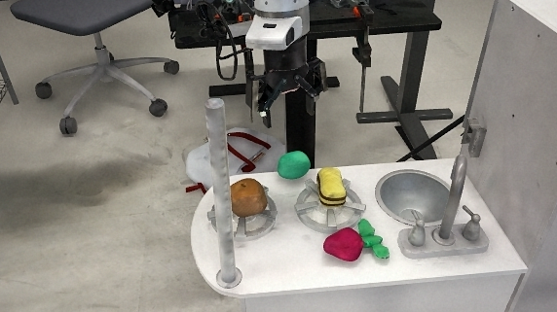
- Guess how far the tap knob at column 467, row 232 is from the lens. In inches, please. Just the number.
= 32.4
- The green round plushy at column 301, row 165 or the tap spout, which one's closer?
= tap spout
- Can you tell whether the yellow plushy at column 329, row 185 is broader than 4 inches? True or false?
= false
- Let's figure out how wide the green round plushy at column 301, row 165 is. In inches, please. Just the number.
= 2.7
